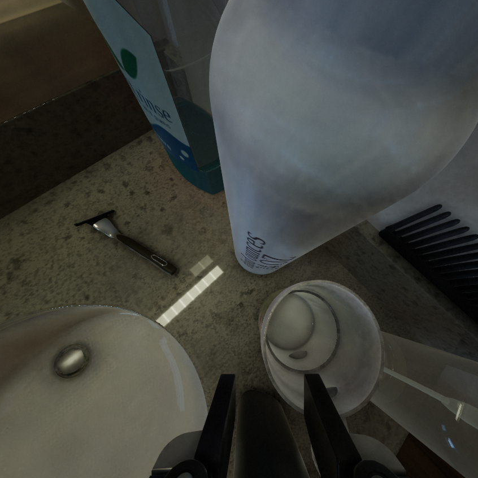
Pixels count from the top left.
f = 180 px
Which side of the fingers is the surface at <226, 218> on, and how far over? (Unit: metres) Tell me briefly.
Should be 0.052m left.

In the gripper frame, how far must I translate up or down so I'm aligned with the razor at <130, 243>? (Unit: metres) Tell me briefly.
Shift 0.081m up to line up.

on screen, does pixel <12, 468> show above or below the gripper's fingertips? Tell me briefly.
Pixel <12, 468> appears below the gripper's fingertips in the frame.

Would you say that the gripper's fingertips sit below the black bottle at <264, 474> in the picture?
No.

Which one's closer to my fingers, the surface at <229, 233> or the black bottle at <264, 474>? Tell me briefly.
I'd say the black bottle at <264, 474>.

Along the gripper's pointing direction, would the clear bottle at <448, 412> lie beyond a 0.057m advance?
no

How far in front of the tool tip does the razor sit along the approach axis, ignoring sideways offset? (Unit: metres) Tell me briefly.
Approximately 0.135m.

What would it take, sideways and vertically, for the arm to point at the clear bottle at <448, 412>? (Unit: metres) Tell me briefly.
0.117m right and 0.034m down should do it.

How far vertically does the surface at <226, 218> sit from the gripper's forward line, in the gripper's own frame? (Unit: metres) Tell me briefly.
That's 0.120m up, gripper frame.

